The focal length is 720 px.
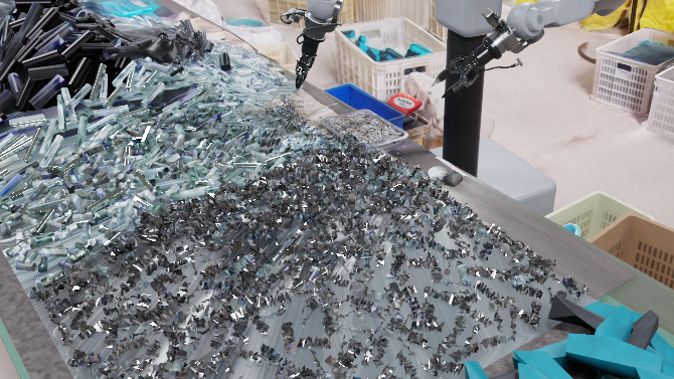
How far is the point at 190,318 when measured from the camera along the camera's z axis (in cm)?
139.9

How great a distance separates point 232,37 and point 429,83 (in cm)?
85.2

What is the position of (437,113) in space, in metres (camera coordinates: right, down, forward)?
(0.430, -0.324, 3.098)

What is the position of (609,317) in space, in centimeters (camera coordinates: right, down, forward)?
(51.3, 24.0, 131.4)

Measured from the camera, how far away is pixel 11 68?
2282 millimetres

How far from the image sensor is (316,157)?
1.899 m

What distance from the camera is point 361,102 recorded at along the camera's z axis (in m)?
3.014

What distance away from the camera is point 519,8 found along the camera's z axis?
191.0 cm

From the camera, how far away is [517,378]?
3.955 ft

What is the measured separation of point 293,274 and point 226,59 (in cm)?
119.3

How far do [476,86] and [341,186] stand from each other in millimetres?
848

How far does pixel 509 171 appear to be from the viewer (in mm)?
2628

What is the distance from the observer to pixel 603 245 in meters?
2.041

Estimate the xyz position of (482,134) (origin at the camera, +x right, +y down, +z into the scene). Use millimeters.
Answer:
(624, -236, 3083)

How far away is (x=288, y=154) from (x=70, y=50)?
74.8 cm

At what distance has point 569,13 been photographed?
196.2 centimetres

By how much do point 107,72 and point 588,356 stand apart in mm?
1684
